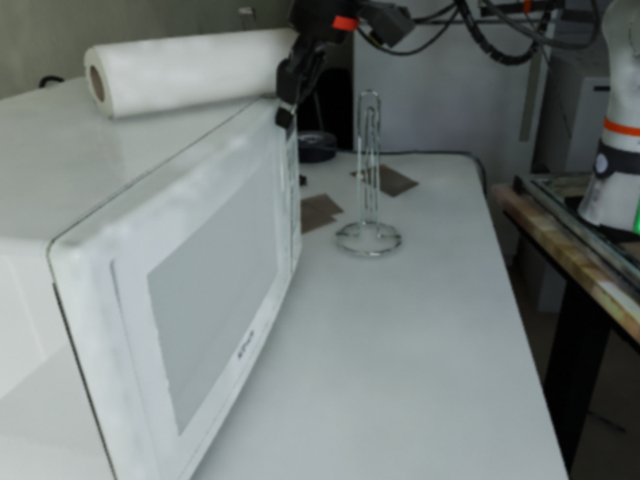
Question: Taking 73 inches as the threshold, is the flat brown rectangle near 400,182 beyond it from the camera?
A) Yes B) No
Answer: B) No

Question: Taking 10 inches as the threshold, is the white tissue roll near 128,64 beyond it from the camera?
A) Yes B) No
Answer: A) Yes

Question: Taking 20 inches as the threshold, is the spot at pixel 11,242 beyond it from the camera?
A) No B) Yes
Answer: A) No

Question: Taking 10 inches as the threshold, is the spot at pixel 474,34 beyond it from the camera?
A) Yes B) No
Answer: A) Yes

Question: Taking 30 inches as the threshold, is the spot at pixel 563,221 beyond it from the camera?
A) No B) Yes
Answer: B) Yes

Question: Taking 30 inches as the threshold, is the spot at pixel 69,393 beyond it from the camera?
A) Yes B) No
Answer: B) No

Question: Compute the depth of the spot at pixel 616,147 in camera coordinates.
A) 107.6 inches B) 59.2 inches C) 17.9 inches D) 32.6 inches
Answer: D) 32.6 inches

